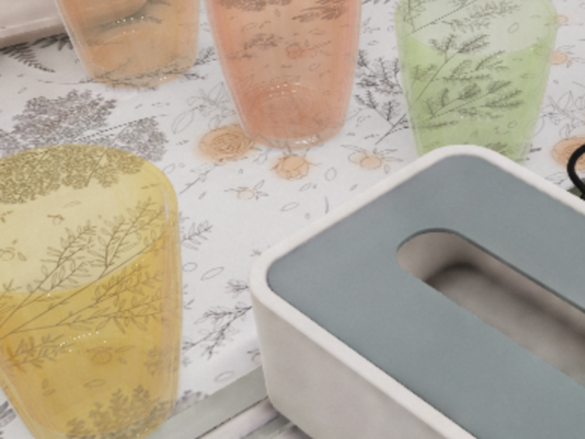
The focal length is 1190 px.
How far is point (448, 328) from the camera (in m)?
0.412
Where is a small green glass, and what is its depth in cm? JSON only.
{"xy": [469, 58], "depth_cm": 51.2}
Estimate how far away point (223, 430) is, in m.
0.463
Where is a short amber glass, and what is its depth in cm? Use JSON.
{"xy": [95, 367], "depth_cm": 41.0}
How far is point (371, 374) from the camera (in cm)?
39.4
